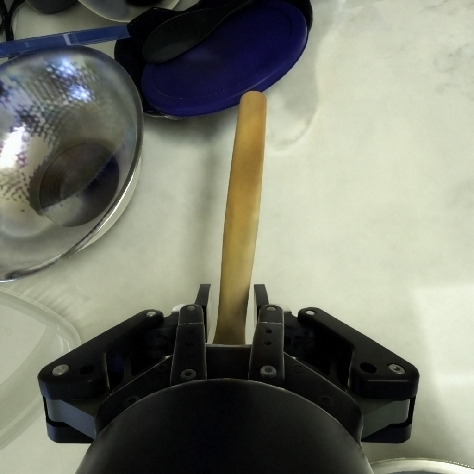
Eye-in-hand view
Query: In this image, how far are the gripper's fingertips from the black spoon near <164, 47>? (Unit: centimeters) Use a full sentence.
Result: The gap between the jaw tips and the black spoon near <164, 47> is about 32.4 centimetres.
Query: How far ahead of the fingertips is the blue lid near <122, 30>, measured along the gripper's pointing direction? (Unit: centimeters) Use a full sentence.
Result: Moving straight along its axis, the tool tip reaches the level of the blue lid near <122, 30> after 20.7 centimetres.
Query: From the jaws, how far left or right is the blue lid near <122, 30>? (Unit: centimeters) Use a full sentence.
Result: The left/right displacement of the blue lid near <122, 30> relative to the tool tip is 12.9 centimetres to the left.
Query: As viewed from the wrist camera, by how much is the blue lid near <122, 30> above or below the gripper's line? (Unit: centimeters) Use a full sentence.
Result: The up/down move of the end effector in its own frame that lines it up with the blue lid near <122, 30> is 24.0 centimetres up.
